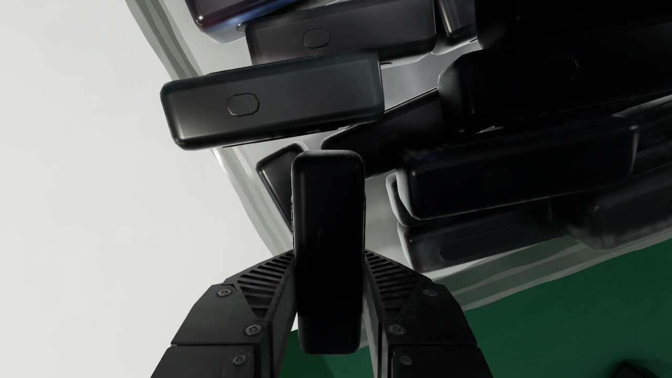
- camera-to-point column 610, row 366 distance (millimeters): 255
- point column 247, row 335 distance from viewpoint (millimeters): 73
- camera depth of point column 167, row 83 (millimeters): 113
- more remote of point column 336, row 42 and point column 258, row 324: point column 336, row 42
- point column 376, row 294 distance from viewpoint (millimeters): 96
- point column 453, row 354 z distance from camera (millimeters): 66
